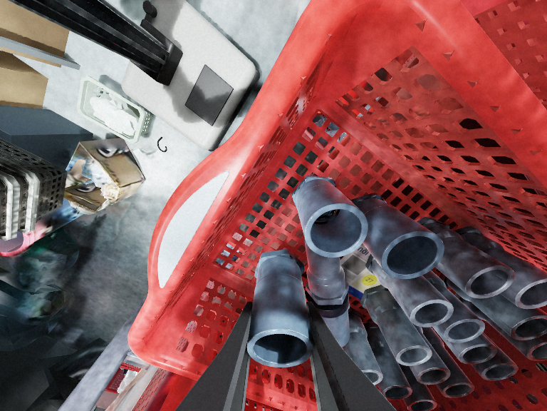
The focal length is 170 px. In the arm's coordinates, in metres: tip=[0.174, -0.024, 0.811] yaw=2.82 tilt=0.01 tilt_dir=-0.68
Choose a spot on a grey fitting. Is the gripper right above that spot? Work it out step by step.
Grey fitting: at (323, 217)
Where the gripper would land: (275, 151)
Error right in the picture ~ 0.035 m
Error up in the picture ~ 0.040 m, after correcting for the viewing angle (in raw pixels, the point is below the landing spot)
Picture right, in the arm's axes = (cos(yaw), sin(yaw)) = (cos(2.82), sin(2.82)) = (-0.949, 0.316)
Picture up, in the arm's axes = (-sin(yaw), cos(yaw)) = (-0.316, -0.949)
Move = error right * picture right + error up * picture up = 0.035 * (-0.949, 0.316) + 0.040 * (-0.316, -0.949) = (-0.046, -0.027) m
Goal = tip + move = (0.174, -0.024) + (-0.046, -0.027) = (0.128, -0.051) m
Length of the move = sqrt((-0.046)**2 + (-0.027)**2) = 0.053 m
Lined up (within 0.02 m)? 0.053 >= 0.02, so no
